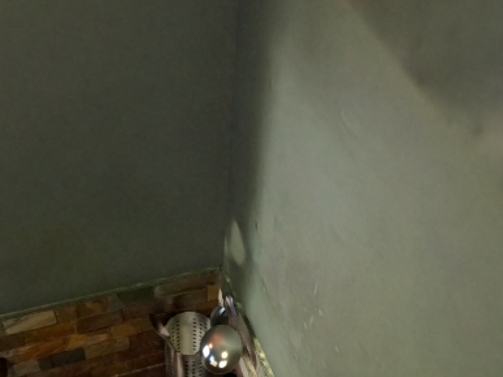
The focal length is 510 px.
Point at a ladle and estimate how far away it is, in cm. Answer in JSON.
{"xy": [214, 350], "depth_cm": 93.8}
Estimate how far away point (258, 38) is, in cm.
68.9
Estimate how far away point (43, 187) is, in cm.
82.9
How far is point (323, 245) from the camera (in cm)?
61.9
